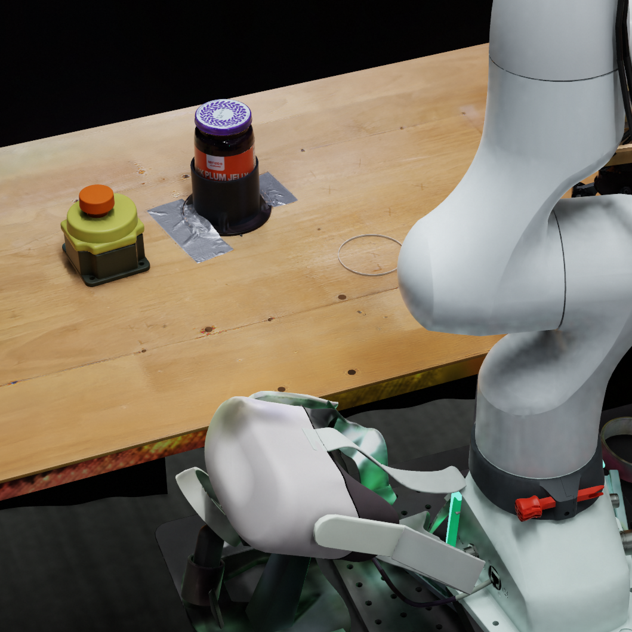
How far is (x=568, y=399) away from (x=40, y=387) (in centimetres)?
66.4

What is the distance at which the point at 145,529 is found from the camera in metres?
3.149

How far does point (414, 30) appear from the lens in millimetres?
2923

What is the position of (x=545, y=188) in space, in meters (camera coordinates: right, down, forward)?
(0.181, -0.100, 1.550)

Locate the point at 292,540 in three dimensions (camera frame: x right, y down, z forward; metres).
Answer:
(-0.020, 0.193, 1.686)

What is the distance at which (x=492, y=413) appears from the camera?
1.708 metres

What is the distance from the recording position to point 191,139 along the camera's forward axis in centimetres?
247.5

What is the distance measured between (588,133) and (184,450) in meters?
0.692

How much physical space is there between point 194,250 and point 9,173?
285 mm

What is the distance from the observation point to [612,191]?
2.069 metres

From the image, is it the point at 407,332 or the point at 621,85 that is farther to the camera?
the point at 407,332

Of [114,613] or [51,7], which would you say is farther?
[114,613]

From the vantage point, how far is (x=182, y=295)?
222.2cm

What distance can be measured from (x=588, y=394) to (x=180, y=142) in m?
0.932

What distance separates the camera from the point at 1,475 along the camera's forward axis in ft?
6.532

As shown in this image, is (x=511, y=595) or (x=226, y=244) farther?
(x=226, y=244)

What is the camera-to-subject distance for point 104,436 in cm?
203.6

